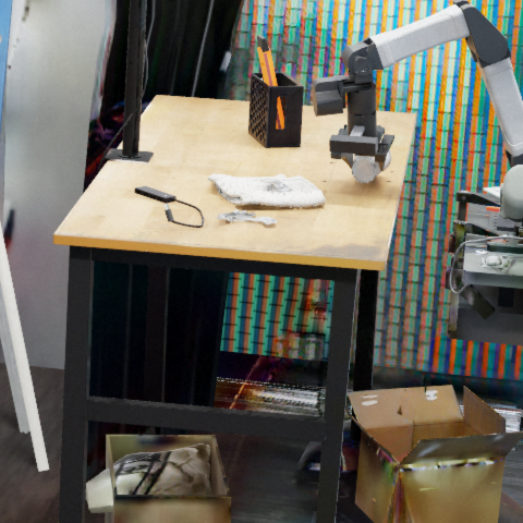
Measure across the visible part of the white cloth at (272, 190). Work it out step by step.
Actual span ≈ 21.5 cm
Edge pixels: (215, 188), (322, 192)
Span in the image = √((322 − 215)² + (192 − 188)²) = 107 px
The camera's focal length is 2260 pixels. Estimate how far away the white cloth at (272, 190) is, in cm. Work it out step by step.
Distance from the camera = focal length × actual span / span in the image = 2260 × 21.5 / 107 = 454.1 cm
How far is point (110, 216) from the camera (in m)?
4.226
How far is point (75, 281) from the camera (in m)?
4.163
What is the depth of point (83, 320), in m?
4.182
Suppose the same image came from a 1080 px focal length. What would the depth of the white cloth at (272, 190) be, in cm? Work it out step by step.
Distance from the camera = focal length × actual span / span in the image = 1080 × 21.5 / 107 = 217.0 cm
